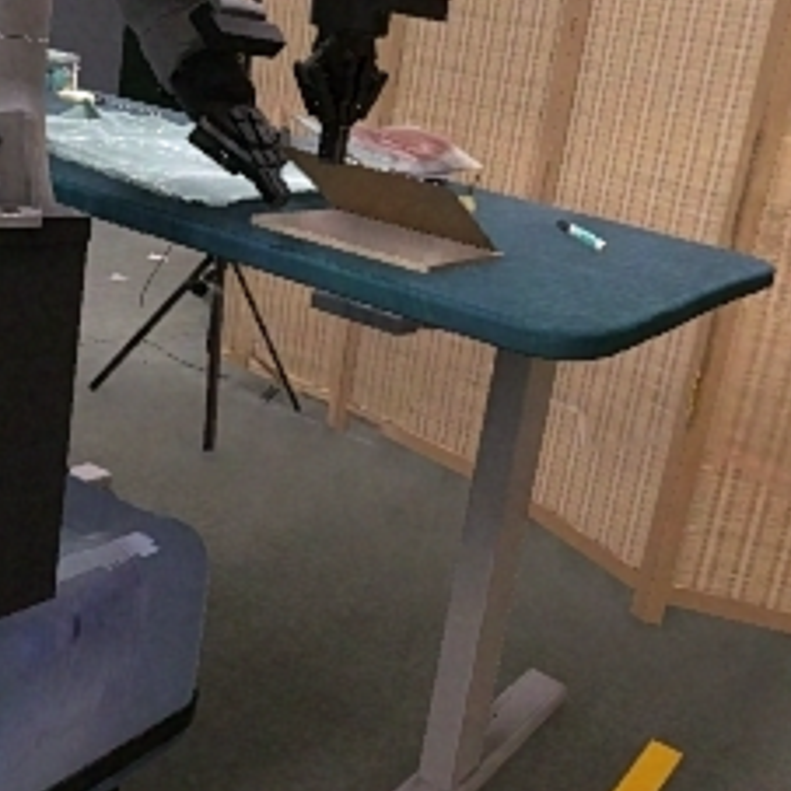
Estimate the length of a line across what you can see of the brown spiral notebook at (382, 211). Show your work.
Real size ≈ 9.0 cm
Edge pixels: (370, 258), (394, 172)
Size in pixels = √((394 - 370)² + (258 - 172)²) = 89 px
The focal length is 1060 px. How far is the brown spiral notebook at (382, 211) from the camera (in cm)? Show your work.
Distance from the camera = focal length × real size / size in pixels = 1060 × 9.0 / 89 = 107.2 cm
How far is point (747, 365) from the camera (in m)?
1.848
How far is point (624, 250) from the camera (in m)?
1.340
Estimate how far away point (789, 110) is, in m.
1.770
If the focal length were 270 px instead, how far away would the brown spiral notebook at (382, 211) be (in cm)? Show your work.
Distance from the camera = focal length × real size / size in pixels = 270 × 9.0 / 89 = 27.3 cm
